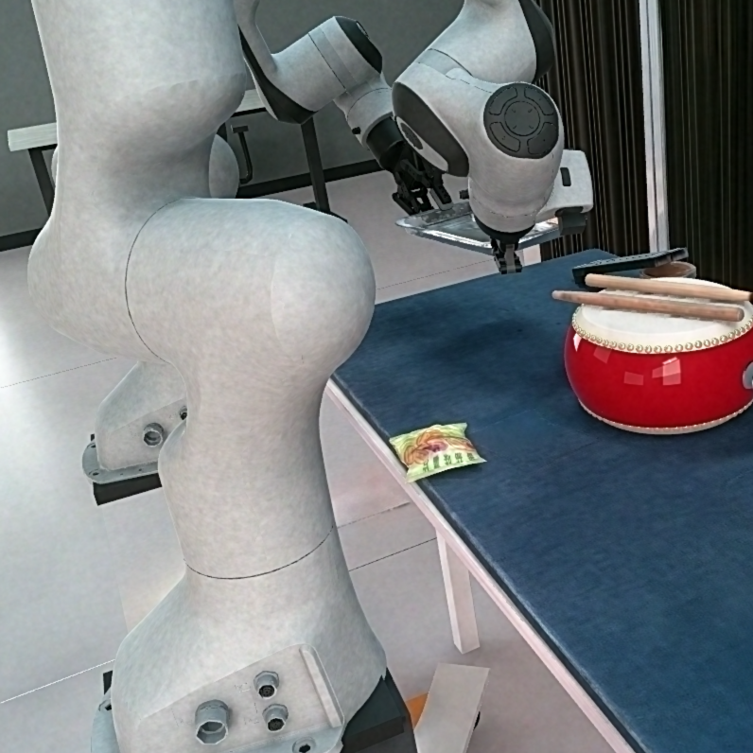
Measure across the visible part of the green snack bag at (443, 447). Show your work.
Physical span ~ 7.9 cm
Edges: (401, 459), (469, 440)
Span in pixels = sqrt((469 - 401)**2 + (459 - 440)**2) = 71 px
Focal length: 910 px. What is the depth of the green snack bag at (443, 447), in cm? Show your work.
Depth = focal length * physical span / span in pixels = 910 * 7.9 / 71 = 101.3 cm
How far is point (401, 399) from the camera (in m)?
1.198
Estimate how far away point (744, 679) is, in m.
0.677
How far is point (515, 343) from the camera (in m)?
1.328
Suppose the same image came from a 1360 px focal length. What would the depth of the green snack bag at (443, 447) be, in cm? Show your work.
Depth = focal length * physical span / span in pixels = 1360 * 7.9 / 71 = 151.3 cm
